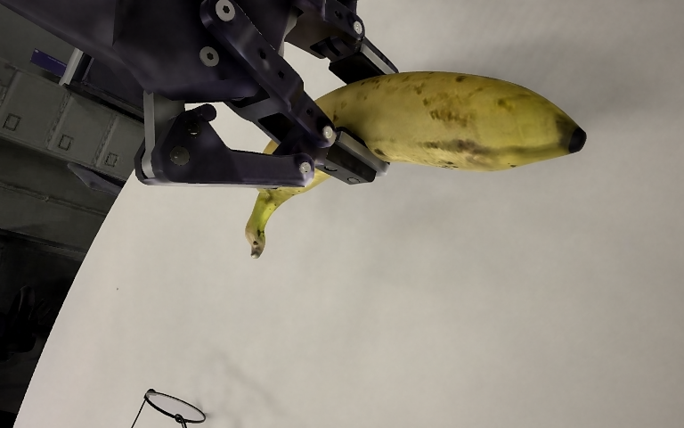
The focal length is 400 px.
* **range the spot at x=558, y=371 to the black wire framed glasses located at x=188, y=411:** 25.1 cm
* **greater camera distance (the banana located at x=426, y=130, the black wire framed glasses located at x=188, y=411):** the black wire framed glasses
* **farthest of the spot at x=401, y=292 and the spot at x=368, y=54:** the spot at x=401, y=292
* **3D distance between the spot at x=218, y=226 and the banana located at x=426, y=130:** 28.2 cm
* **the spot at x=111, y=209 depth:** 67.9 cm
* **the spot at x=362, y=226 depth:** 24.9 cm
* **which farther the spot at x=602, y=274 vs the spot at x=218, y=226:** the spot at x=218, y=226
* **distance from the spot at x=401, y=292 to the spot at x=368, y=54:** 12.0 cm
